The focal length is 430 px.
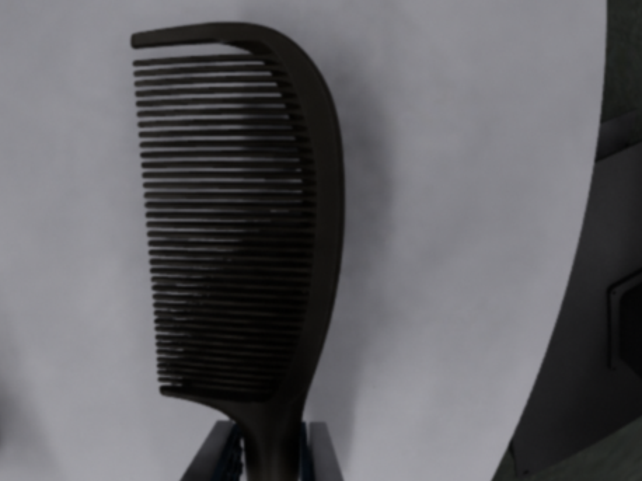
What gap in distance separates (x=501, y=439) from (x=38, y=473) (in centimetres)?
26.5

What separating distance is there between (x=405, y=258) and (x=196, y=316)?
0.260 ft

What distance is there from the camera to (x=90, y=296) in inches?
6.18

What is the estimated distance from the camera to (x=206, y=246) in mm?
106

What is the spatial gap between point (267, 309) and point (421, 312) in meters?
0.074

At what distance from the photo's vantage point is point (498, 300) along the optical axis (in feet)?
0.533

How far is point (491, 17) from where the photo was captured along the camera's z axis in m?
0.128

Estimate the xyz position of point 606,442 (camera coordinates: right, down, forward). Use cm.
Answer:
(93.8, 65.8, 108.3)

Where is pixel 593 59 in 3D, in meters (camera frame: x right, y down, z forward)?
(0.105, -0.068, 0.131)

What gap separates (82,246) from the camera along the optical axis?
150 mm

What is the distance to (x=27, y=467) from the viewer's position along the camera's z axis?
0.635 feet

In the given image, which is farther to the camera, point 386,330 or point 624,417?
point 624,417

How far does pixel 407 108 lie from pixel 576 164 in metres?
0.072

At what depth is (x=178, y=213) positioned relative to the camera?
10.4 centimetres

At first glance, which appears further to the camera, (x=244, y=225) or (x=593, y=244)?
(x=593, y=244)

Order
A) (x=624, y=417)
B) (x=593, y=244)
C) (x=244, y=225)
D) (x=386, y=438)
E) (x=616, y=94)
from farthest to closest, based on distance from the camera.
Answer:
(x=616, y=94)
(x=624, y=417)
(x=593, y=244)
(x=386, y=438)
(x=244, y=225)

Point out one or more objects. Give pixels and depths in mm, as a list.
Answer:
- dark brown comb (227,366): 117 mm

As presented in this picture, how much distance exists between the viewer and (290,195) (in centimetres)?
10.2
